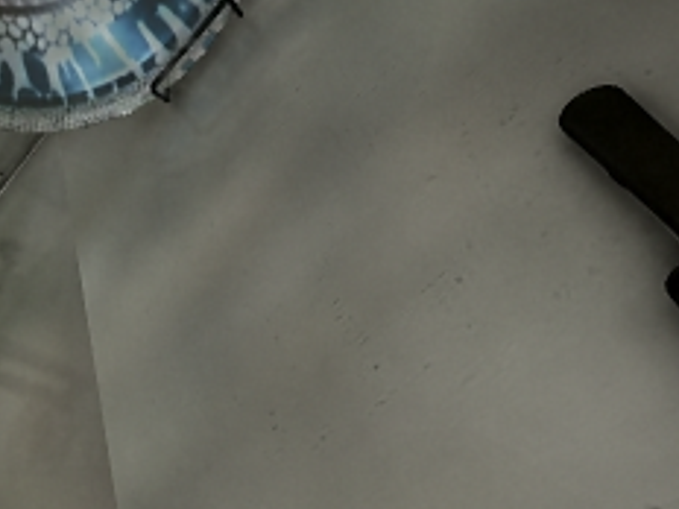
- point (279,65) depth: 39 cm
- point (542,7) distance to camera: 28 cm
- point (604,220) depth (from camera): 21 cm
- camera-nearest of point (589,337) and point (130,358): Point (589,337)
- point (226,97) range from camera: 42 cm
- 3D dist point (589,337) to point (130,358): 28 cm
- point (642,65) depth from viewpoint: 24 cm
